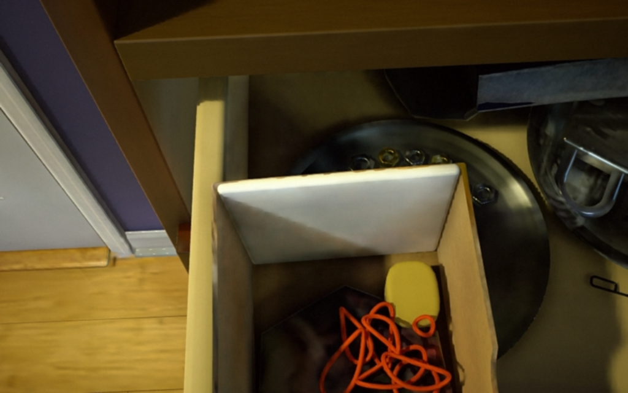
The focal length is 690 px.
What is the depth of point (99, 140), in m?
1.039
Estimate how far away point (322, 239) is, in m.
0.272
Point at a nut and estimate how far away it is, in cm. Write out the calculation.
Position in the image: (359, 159)
Edges: (349, 162), (373, 161)
Apparent span = √((373 - 349)² + (162 - 161)²) = 24 px
Physical span ≈ 1.1 cm
Distance = focal length × physical span / apparent span = 690 × 1.1 / 24 = 31.6 cm
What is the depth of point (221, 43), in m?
0.225
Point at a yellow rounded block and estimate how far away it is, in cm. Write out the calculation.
Position in the image: (411, 284)
Edges: (407, 261), (414, 319)
Apparent span = √((414 - 407)² + (319 - 261)²) = 58 px
Physical span ≈ 2.3 cm
Distance = focal length × physical span / apparent span = 690 × 2.3 / 58 = 27.4 cm
